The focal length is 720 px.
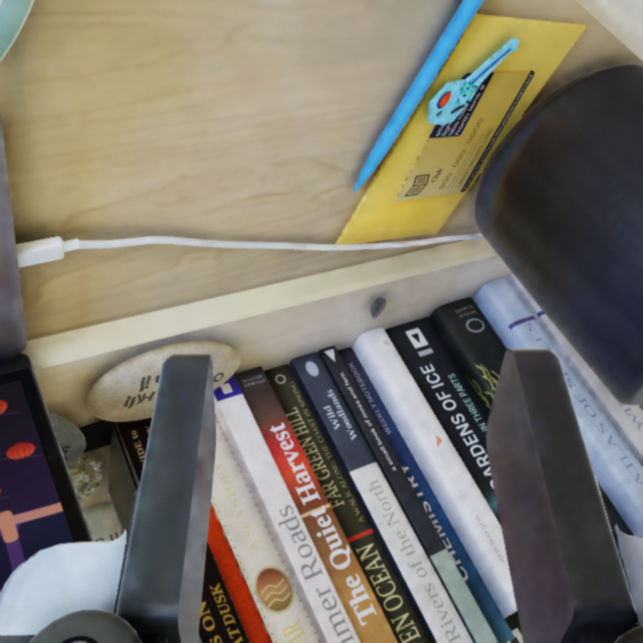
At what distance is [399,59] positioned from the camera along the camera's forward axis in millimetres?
323

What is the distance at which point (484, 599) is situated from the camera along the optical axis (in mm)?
424

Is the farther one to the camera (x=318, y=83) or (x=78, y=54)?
(x=318, y=83)

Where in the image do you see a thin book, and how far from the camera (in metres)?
(459,598), 0.411 metres

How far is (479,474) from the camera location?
46.0cm

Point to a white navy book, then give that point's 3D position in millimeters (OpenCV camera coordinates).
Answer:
(413, 561), at (54, 140, 418)

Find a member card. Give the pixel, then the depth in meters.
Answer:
(497,97), 0.372 meters

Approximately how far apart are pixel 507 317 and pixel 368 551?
0.197 meters

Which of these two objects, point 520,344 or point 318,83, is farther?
point 520,344

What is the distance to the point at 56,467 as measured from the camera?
0.310m

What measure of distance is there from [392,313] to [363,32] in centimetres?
23.0

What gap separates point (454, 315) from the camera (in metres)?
0.518

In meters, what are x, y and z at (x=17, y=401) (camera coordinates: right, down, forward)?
(-0.140, 0.037, 0.331)

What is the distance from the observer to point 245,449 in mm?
429

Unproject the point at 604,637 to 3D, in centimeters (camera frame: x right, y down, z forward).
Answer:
(2.8, 3.1, 7.1)

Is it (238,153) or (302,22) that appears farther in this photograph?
(238,153)

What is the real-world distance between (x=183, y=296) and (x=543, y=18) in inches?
9.12

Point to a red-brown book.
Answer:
(256, 393)

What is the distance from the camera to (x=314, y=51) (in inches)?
11.69

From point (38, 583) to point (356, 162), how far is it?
31.7 cm

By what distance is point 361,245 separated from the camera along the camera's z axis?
1.401ft
